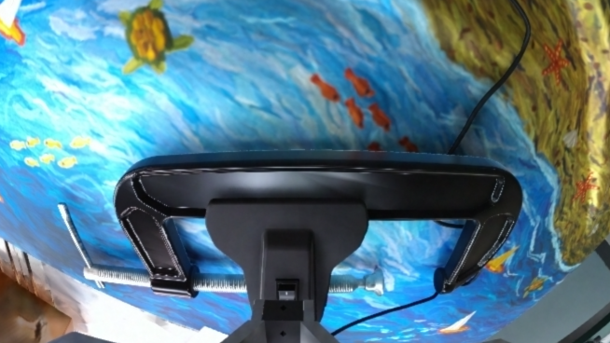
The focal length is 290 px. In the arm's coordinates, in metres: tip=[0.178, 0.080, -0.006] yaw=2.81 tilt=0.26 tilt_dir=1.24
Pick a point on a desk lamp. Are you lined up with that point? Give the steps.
Desk lamp: pixel (265, 228)
Going straight down, the gripper lands at: (286, 269)
Error right in the picture ≈ -0.013 m
Error up in the picture ≈ 0.018 m
Picture right, in the arm's axes = (cos(yaw), sin(yaw)) = (cos(2.81), sin(2.81)) = (-0.946, 0.326)
Picture up, in the arm's axes = (-sin(yaw), cos(yaw)) = (-0.326, -0.946)
Move = error right × picture right + error up × picture up = -0.013 × (-0.946, 0.326) + 0.018 × (-0.326, -0.946) = (0.006, -0.021) m
Goal = tip + move = (0.178, 0.080) + (0.006, -0.021) = (0.184, 0.059) m
Distance to move = √(0.006² + (-0.021)²) = 0.022 m
Lined up (within 0.02 m)? 0.022 ≥ 0.02, so no
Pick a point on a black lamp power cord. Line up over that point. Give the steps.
Black lamp power cord: pixel (457, 142)
Going straight down, the gripper lands at: (286, 269)
Error right in the picture ≈ 0.111 m
Error up in the picture ≈ 0.061 m
Picture right, in the arm's axes = (cos(yaw), sin(yaw)) = (cos(2.81), sin(2.81)) = (-0.946, 0.326)
Picture up, in the arm's axes = (-sin(yaw), cos(yaw)) = (-0.326, -0.946)
Move = error right × picture right + error up × picture up = 0.111 × (-0.946, 0.326) + 0.061 × (-0.326, -0.946) = (-0.125, -0.022) m
Goal = tip + move = (0.178, 0.080) + (-0.125, -0.022) = (0.053, 0.058) m
Distance to move = √((-0.125)² + (-0.022)²) = 0.127 m
Already lined up (within 0.02 m)? 0.127 ≥ 0.02, so no
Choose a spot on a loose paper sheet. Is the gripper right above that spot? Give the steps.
Loose paper sheet: pixel (96, 307)
Going straight down, the gripper lands at: (286, 269)
Error right in the picture ≈ -0.265 m
Error up in the picture ≈ -0.168 m
Picture right, in the arm's axes = (cos(yaw), sin(yaw)) = (cos(2.81), sin(2.81)) = (-0.946, 0.326)
Picture up, in the arm's axes = (-sin(yaw), cos(yaw)) = (-0.326, -0.946)
Move = error right × picture right + error up × picture up = -0.265 × (-0.946, 0.326) + (-0.168) × (-0.326, -0.946) = (0.305, 0.073) m
Goal = tip + move = (0.178, 0.080) + (0.305, 0.073) = (0.483, 0.153) m
Distance to move = √(0.305² + 0.073²) = 0.314 m
Lined up (within 0.02 m)? 0.314 ≥ 0.02, so no
